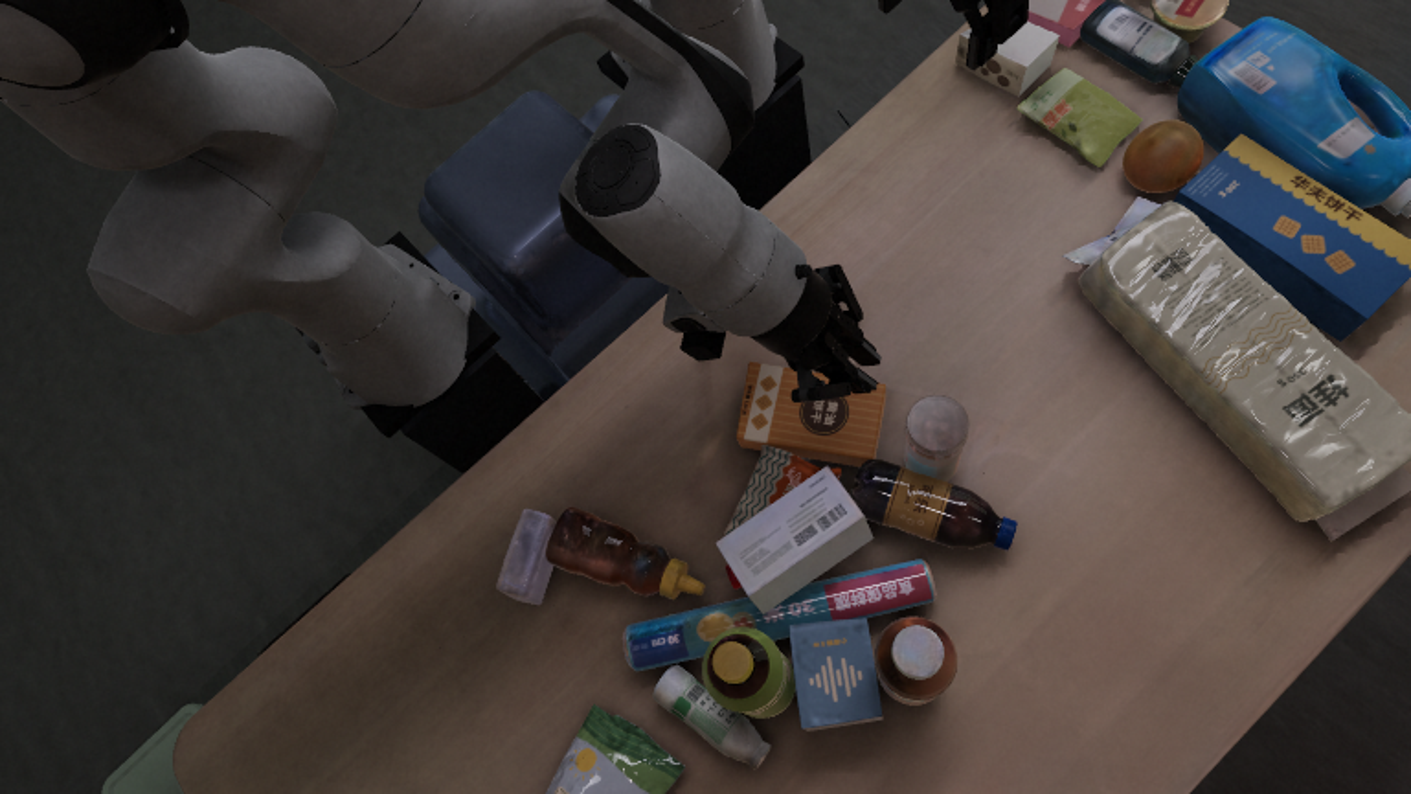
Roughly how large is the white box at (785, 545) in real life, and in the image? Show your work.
True span ~ 12.5 cm
Edges: (738, 579), (853, 499)
Apparent span = sqrt((853 - 738)**2 + (579 - 499)**2) = 140 px
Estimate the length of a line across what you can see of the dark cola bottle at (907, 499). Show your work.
True span ~ 13.9 cm
Edges: (854, 482), (999, 531)
Apparent span = sqrt((999 - 854)**2 + (531 - 482)**2) = 153 px
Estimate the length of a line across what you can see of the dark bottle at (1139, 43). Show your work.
True span ~ 11.3 cm
Edges: (1091, 14), (1177, 67)
Apparent span = sqrt((1177 - 1091)**2 + (67 - 14)**2) = 101 px
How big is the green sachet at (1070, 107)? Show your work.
True span ~ 10.5 cm
Edges: (1041, 86), (1118, 141)
Apparent span = sqrt((1118 - 1041)**2 + (141 - 86)**2) = 95 px
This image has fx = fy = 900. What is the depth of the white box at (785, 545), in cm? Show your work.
Depth = focal length * true span / apparent span = 900 * 12.5 / 140 = 80.4 cm
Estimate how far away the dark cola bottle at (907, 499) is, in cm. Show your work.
Depth = focal length * true span / apparent span = 900 * 13.9 / 153 = 81.8 cm
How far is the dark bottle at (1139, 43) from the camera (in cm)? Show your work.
Depth = focal length * true span / apparent span = 900 * 11.3 / 101 = 100.7 cm
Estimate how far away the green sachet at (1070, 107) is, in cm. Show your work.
Depth = focal length * true span / apparent span = 900 * 10.5 / 95 = 99.5 cm
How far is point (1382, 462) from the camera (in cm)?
76.5
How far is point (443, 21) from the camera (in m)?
0.49
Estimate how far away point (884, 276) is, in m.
0.99
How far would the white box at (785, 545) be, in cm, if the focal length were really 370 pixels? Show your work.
Depth = focal length * true span / apparent span = 370 * 12.5 / 140 = 33.0 cm
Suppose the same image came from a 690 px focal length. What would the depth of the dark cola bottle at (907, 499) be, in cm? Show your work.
Depth = focal length * true span / apparent span = 690 * 13.9 / 153 = 62.7 cm
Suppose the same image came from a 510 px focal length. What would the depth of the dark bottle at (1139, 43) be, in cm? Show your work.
Depth = focal length * true span / apparent span = 510 * 11.3 / 101 = 57.1 cm
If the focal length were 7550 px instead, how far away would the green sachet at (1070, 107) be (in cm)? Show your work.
Depth = focal length * true span / apparent span = 7550 * 10.5 / 95 = 834.5 cm
